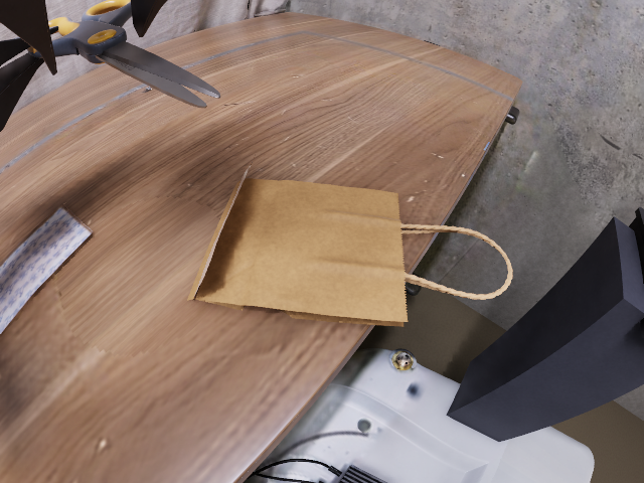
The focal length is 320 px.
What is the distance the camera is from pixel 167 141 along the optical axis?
298mm

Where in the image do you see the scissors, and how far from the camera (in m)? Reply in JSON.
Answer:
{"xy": [107, 46], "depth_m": 0.113}

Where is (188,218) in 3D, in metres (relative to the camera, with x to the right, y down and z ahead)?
(-0.101, -0.017, 0.228)

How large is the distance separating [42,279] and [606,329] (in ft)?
1.67

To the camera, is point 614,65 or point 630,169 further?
point 630,169

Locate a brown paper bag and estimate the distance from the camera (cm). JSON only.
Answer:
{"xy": [319, 275], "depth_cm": 19.1}

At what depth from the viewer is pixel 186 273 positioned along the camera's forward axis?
0.644 ft

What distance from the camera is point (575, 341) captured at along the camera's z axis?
264 mm

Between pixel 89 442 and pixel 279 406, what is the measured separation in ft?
0.37

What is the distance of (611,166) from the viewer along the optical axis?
21.21 inches

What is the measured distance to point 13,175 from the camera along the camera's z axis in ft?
0.85

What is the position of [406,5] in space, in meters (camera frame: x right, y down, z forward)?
(0.214, -0.601, 0.643)

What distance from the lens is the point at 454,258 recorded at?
1.07m

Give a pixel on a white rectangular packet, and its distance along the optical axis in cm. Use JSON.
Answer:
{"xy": [44, 262], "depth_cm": 18.6}

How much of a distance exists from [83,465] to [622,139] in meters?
0.98

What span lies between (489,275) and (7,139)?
4.317 feet

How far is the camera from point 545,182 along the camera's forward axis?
2.278 feet

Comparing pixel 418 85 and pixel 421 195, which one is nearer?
pixel 421 195

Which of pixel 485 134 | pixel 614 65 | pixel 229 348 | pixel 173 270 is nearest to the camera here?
pixel 229 348

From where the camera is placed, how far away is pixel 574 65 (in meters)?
0.48
